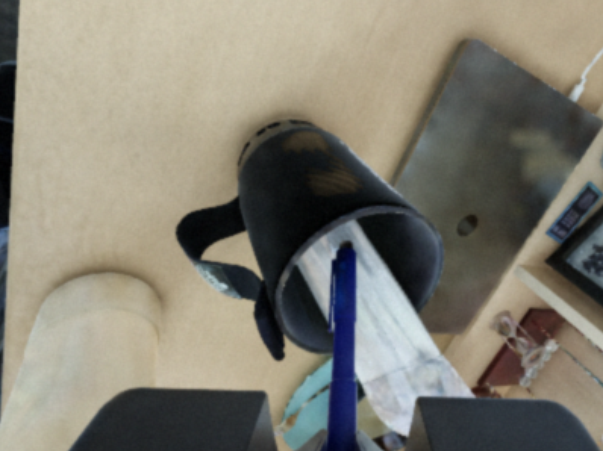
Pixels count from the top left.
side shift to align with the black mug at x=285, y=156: 3.9cm to the left.
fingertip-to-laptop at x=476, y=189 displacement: 15.0cm to the right, 0.7cm up and 31.2cm forward.
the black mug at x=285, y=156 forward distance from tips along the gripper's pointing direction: 13.8cm.
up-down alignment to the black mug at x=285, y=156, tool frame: 8.2cm up.
